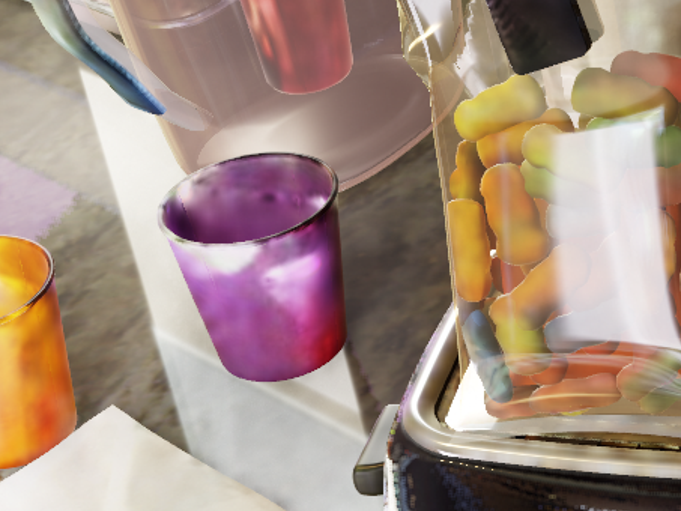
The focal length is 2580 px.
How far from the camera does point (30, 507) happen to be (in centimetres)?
114.0

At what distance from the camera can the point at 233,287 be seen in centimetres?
115.0

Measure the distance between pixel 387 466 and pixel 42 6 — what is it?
45.6 cm

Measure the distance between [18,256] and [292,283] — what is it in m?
0.130

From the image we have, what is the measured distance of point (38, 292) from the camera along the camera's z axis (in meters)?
1.135

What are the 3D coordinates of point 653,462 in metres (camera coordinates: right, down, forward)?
(0.095, 0.063, 0.779)

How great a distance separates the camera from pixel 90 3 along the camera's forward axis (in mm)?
1470

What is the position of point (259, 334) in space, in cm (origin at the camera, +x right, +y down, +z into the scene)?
(-3.7, 3.6, 116.6)

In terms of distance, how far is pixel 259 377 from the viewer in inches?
46.68

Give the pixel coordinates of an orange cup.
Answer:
(0, 409)

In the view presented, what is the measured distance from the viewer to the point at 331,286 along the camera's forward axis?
3.839 feet

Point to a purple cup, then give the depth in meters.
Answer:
(272, 250), 1.136 meters

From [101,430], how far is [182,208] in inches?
4.27

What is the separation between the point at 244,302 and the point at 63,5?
0.174 meters

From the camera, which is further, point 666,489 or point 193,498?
point 193,498

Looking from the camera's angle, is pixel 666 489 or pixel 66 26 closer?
pixel 666 489

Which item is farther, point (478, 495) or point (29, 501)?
point (29, 501)

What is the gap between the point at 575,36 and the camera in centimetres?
67.6

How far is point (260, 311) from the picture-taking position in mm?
1157
